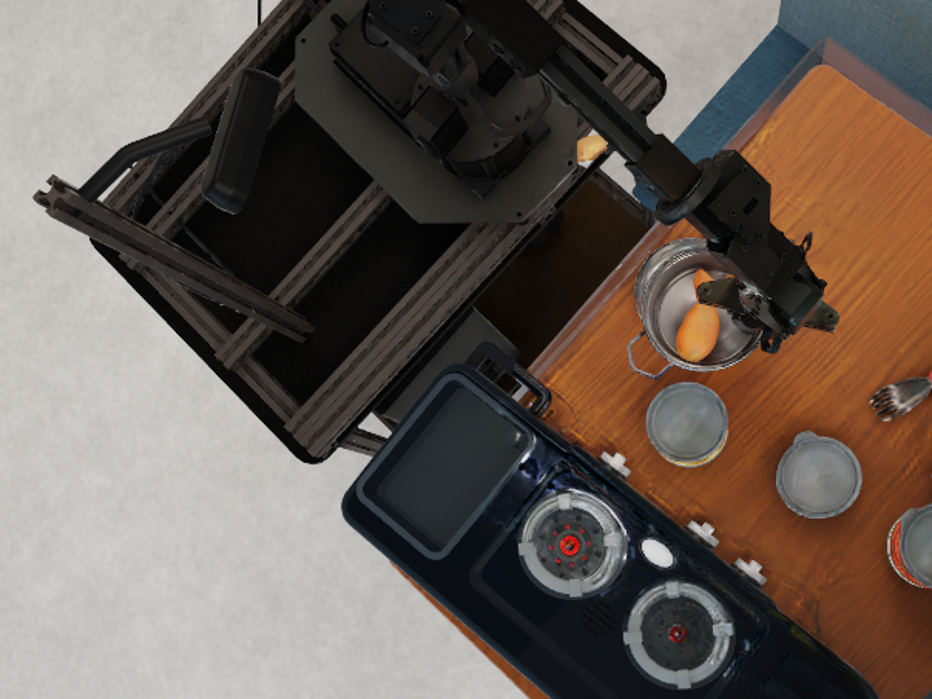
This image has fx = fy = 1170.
Planning a pinch grasp: is the short can located at [826, 480] narrower than the 11 cm finger gap? Write 1 for yes and 0 for no. -> 1
